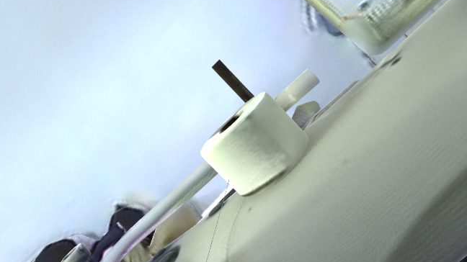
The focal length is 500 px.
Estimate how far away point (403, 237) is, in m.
0.205
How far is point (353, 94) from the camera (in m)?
0.227
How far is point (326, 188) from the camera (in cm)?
20.4
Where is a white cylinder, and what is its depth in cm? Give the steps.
Position in the image: (264, 129)
Edge pixels: (224, 178), (288, 114)
Apparent size = sqrt((288 - 224)^2 + (178 - 114)^2) = 91 px
Physical size: about 4.0 cm
Distance from the camera = focal length * physical size / apparent size = 500 * 4.0 / 91 = 22.0 cm
